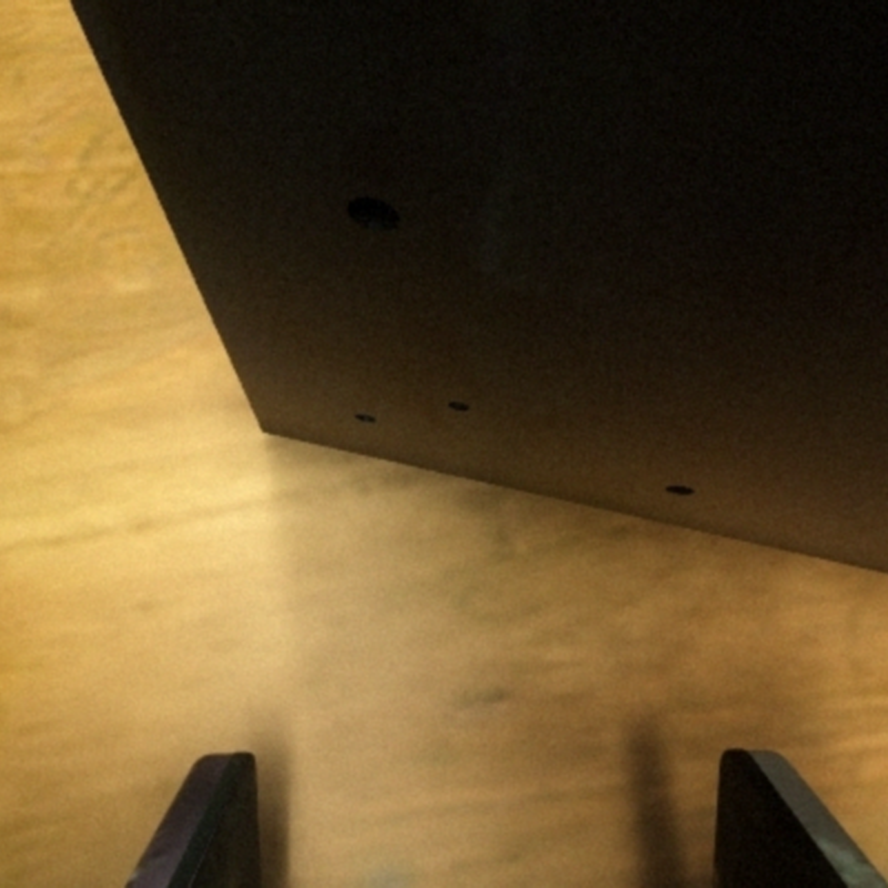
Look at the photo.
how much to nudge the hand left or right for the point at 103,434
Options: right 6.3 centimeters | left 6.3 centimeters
left 6.3 centimeters
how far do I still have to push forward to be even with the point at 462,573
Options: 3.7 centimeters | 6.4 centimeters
3.7 centimeters
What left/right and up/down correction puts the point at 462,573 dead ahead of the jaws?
Left 0.1 centimeters and up 1.7 centimeters
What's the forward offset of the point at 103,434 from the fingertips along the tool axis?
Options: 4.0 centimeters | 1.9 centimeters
4.0 centimeters
